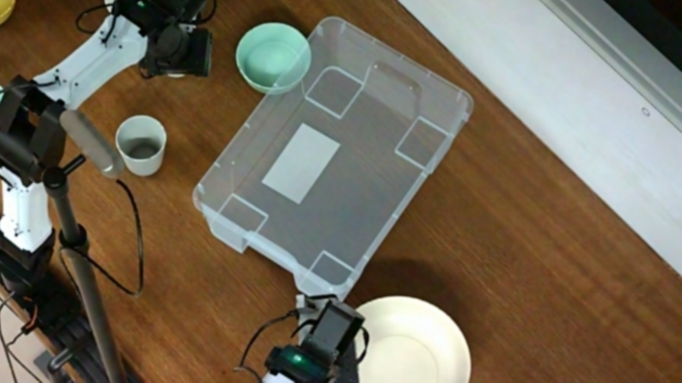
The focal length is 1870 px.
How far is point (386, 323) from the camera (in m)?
2.760
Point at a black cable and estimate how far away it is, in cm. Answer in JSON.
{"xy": [142, 271], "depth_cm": 195.8}
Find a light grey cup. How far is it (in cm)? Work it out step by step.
Pixel: (133, 136)
Opposite edges: (140, 116), (140, 174)
Size in the image = 174 - 116 = 58 px
True size ≈ 9.5 cm
Distance = focal length * true size / size in the image = 1870 * 9.5 / 58 = 306.3 cm
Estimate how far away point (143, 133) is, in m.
2.936
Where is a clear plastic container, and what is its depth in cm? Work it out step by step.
Pixel: (340, 150)
Opposite edges: (257, 106), (404, 208)
Size in the image = sqrt((404 - 257)^2 + (208 - 106)^2) = 179 px
True size ≈ 27.5 cm
Distance = focal length * true size / size in the image = 1870 * 27.5 / 179 = 287.3 cm
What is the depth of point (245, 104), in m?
2.994
